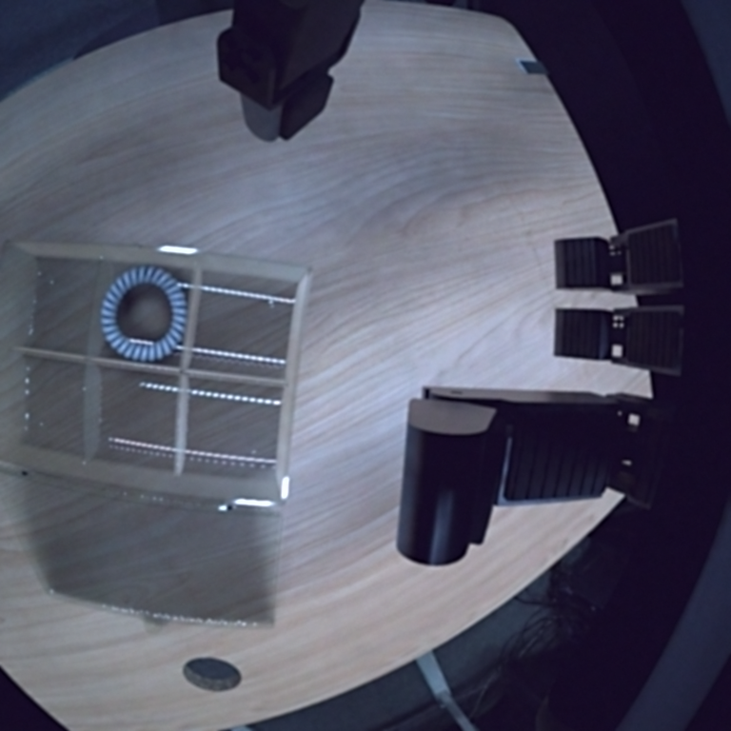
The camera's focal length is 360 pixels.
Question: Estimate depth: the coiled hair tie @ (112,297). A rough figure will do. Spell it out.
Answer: sixteen centimetres

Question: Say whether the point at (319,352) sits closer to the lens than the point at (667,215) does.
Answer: yes

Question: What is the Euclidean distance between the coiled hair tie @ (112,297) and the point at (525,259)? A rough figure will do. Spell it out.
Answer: thirty centimetres

